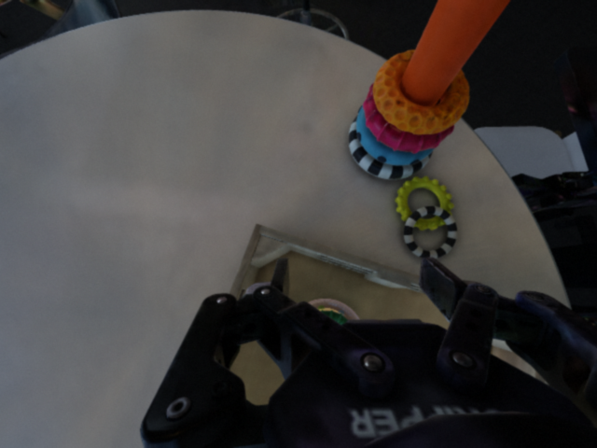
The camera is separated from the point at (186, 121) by 331 millimeters.
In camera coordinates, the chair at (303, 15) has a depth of 1241 millimeters.
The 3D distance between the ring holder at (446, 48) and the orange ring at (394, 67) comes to 59 millimeters.
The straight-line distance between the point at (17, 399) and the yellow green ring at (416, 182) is 486 millimeters.
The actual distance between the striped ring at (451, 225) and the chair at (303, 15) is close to 1459 millimeters.
